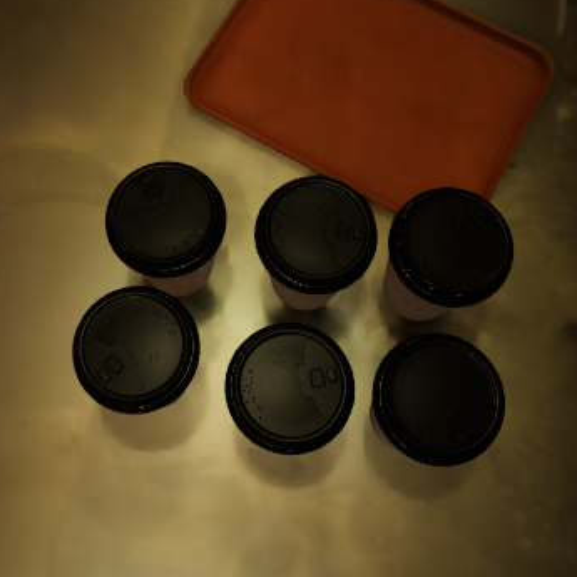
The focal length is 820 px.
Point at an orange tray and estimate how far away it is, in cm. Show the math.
Position in the image: (368, 66)
Edges: (231, 8), (513, 153)
Apparent size = √((513 - 231)² + (153 - 8)²) = 317 px
Real size ≈ 30.5 cm
Depth = focal length · real size / apparent size = 820 · 30.5 / 317 = 78.9 cm
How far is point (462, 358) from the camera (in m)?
0.57
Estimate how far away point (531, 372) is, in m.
0.71
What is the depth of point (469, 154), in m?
0.77
